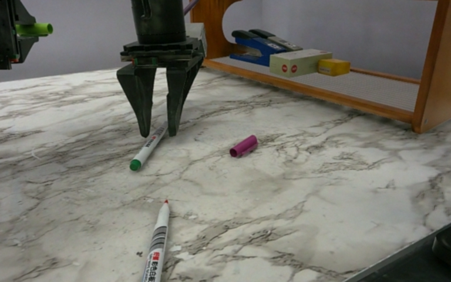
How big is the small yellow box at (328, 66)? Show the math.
Physical span ≈ 5.8 cm
Edges: (317, 65), (349, 70)
Span in pixels = √((349 - 317)² + (70 - 65)²) = 32 px
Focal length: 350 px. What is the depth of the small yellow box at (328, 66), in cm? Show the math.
Distance = focal length × physical span / span in pixels = 350 × 5.8 / 32 = 63.4 cm
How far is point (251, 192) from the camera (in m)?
0.316
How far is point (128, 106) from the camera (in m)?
0.543
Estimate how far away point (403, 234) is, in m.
0.262
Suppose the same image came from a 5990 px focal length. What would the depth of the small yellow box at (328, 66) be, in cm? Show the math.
Distance = focal length × physical span / span in pixels = 5990 × 5.8 / 32 = 1085.7 cm
